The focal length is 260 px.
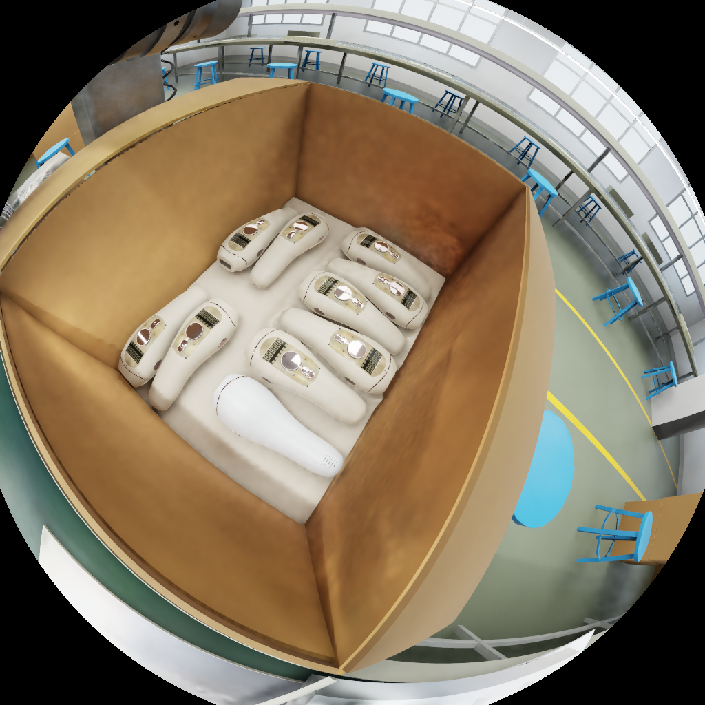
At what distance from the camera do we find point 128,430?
18.0 centimetres

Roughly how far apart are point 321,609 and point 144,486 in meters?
0.149

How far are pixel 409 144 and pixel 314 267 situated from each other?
27.4 cm

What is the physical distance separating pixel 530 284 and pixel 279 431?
31.4 cm

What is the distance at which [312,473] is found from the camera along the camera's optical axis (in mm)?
338

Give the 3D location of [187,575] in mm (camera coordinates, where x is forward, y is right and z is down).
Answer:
(77, -83, 112)

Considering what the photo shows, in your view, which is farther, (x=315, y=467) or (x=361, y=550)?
(x=315, y=467)

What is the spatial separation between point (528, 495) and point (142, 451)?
0.679 metres

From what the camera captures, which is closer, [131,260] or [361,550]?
[361,550]

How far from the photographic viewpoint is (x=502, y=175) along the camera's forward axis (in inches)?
10.73

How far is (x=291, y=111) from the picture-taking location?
29.8cm

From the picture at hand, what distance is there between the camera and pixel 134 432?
0.190 metres

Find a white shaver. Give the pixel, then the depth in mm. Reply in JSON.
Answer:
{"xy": [250, 235], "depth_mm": 391}

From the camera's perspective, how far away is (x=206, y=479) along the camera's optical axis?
0.238 meters

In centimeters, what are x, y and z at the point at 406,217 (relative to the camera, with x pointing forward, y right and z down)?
(43.4, 10.1, -25.1)

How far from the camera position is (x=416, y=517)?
118mm

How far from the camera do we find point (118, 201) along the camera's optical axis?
169 mm
